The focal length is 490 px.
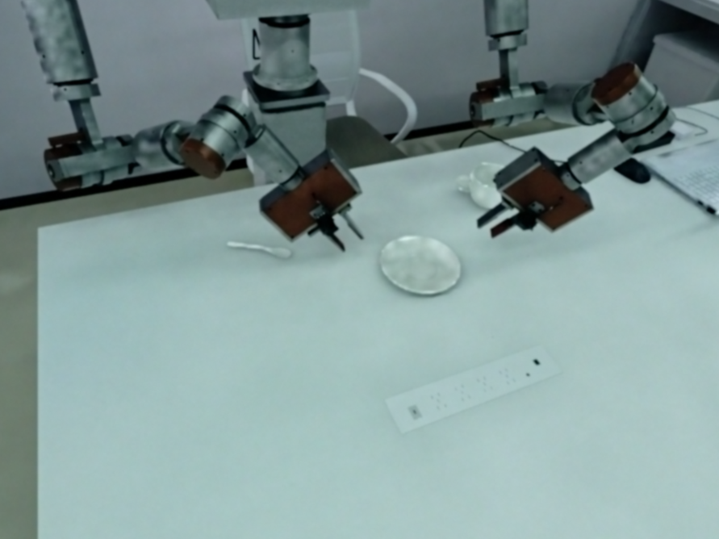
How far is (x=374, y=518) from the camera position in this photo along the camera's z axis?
0.624m

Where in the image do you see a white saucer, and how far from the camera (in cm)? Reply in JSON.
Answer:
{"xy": [409, 252], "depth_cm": 95.6}

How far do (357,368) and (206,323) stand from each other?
260 millimetres

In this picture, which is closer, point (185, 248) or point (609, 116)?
point (609, 116)

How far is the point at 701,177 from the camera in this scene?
3.966 feet

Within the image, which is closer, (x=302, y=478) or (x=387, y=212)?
(x=302, y=478)

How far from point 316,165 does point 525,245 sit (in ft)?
1.577

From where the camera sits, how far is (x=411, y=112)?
67.71 inches

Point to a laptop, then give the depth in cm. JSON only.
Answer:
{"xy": [714, 177], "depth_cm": 121.4}

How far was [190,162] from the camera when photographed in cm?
67.8

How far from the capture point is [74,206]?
6.767 feet

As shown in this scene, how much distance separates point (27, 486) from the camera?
1.282 meters

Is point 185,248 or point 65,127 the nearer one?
point 185,248

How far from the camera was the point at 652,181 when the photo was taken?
47.87 inches

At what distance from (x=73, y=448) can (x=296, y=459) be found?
0.295 m

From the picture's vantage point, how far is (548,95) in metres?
0.906

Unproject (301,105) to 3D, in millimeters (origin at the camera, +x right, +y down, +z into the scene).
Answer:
(-121, -341, 1009)

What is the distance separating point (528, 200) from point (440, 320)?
253mm

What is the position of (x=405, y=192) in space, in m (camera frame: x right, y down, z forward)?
(0.102, -0.174, 1.105)
